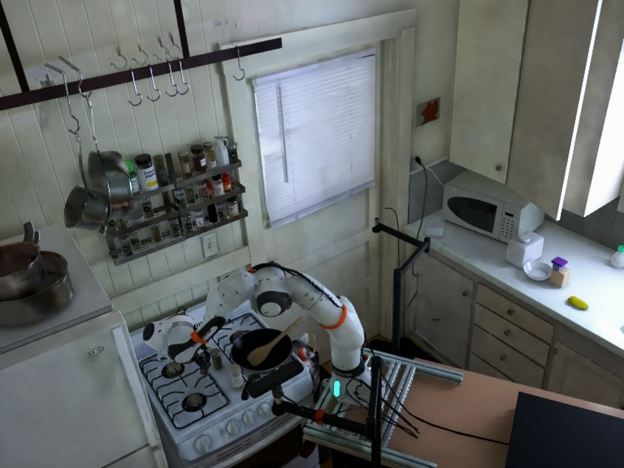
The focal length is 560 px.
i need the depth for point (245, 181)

2.55 meters

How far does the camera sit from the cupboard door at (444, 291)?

3.28 meters

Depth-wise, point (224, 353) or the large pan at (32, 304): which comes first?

The large pan at (32, 304)

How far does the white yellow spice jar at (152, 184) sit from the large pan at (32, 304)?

0.79 meters

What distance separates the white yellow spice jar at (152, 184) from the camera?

2.23 meters

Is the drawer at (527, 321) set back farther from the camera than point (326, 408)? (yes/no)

Yes

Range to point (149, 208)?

2.30 meters

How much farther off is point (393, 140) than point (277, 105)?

0.42 meters

